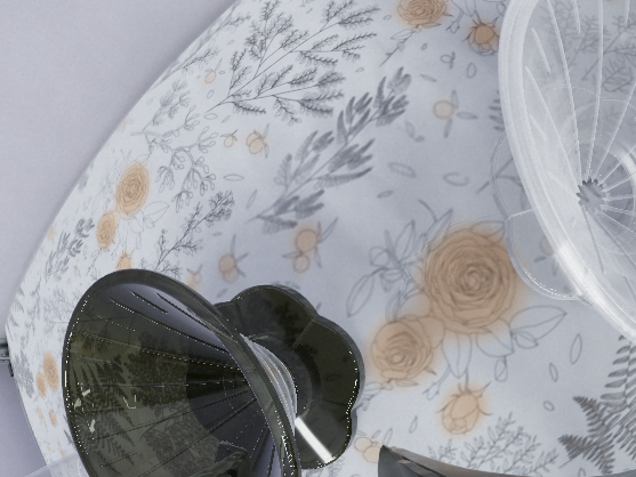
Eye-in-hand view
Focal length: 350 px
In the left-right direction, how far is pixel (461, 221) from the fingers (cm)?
right 6 centimetres
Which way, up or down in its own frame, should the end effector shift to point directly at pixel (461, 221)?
up
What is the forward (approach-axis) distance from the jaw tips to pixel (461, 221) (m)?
approx. 0.07 metres
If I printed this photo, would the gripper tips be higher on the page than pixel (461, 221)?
no
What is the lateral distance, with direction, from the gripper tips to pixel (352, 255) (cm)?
right 2 centimetres
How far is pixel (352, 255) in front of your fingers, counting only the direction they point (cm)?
approx. 8 centimetres
